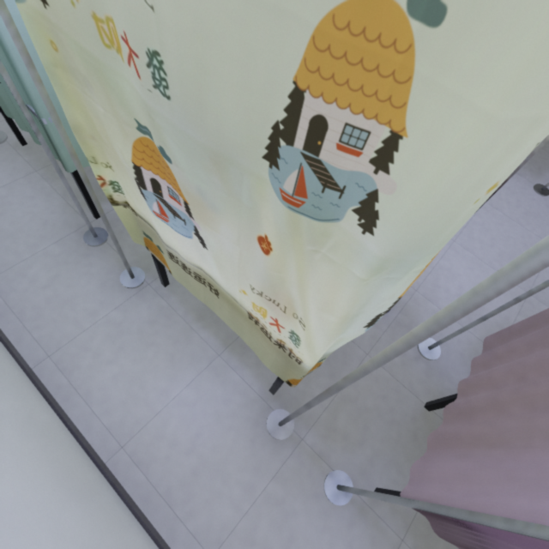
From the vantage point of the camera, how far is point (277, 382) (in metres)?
1.486

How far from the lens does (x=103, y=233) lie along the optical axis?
2.026 metres

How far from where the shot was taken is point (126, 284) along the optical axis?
1.881 metres

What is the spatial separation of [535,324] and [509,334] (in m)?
0.131

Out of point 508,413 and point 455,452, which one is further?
point 455,452

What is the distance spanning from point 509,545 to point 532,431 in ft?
0.918

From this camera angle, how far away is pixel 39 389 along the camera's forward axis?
148.7 cm

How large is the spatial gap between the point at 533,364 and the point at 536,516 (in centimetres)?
54.5

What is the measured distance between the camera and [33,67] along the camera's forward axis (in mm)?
890

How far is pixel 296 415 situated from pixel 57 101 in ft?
5.454

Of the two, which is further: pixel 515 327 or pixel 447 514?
pixel 515 327

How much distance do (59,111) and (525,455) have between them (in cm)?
207.0

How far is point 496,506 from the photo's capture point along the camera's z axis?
76.6 centimetres

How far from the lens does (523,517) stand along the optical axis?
0.688 meters

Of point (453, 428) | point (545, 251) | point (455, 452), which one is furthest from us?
point (453, 428)

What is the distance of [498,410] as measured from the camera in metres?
1.053

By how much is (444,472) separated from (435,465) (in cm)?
7.0

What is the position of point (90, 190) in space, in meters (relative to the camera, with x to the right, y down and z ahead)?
(-0.727, -0.334, 1.285)

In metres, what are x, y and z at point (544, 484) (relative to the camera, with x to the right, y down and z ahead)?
(0.581, 0.452, 0.700)

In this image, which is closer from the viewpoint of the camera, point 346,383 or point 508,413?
point 346,383

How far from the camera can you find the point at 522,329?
1313 mm

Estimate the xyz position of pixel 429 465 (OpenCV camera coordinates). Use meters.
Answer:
(0.535, 0.659, 1.123)

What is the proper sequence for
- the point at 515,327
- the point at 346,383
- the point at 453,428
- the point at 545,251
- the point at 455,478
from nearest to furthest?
the point at 545,251
the point at 346,383
the point at 455,478
the point at 453,428
the point at 515,327
